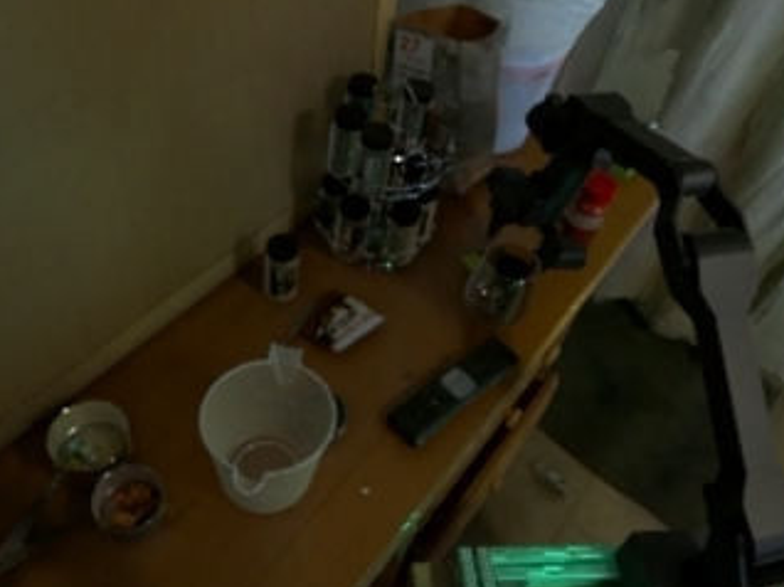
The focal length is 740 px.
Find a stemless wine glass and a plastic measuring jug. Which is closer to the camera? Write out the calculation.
Stemless wine glass: at (511, 309), depth ≈ 94.5 cm
Plastic measuring jug: at (289, 427), depth ≈ 84.6 cm
Compare the depths: 84.6 < 94.5
Closer to the camera: plastic measuring jug
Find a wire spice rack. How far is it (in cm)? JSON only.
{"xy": [373, 245], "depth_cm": 107.0}
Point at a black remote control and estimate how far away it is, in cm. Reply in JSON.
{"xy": [405, 420], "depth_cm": 86.2}
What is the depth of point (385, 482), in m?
0.83
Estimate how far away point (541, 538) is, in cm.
172.5
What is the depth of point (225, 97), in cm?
84.0
